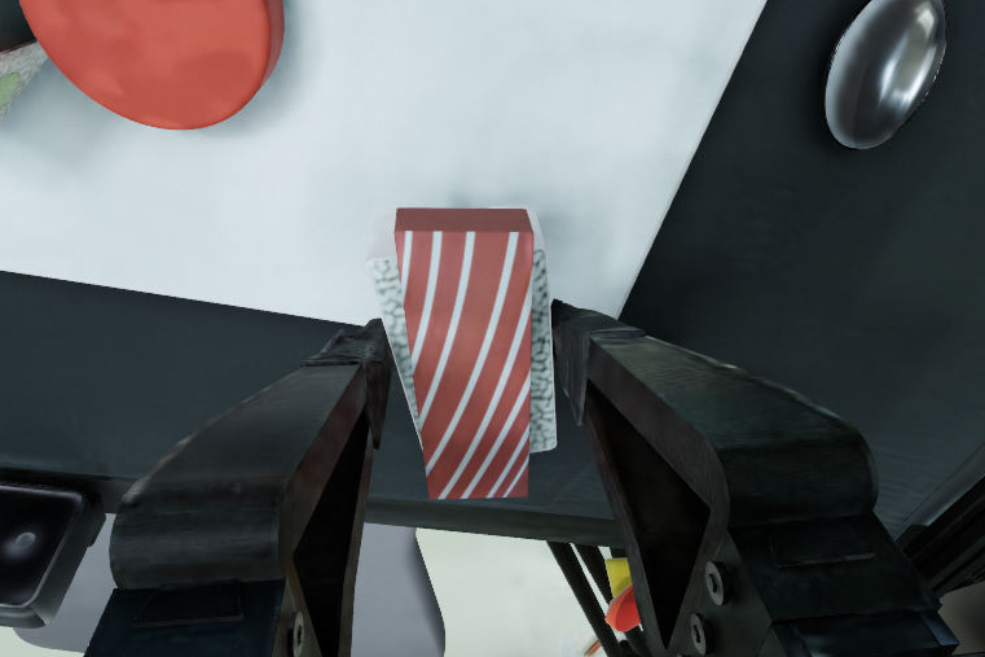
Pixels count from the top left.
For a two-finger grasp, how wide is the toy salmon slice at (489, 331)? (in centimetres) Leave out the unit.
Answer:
2.5
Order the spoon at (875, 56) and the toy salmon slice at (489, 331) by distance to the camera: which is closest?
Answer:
toy salmon slice
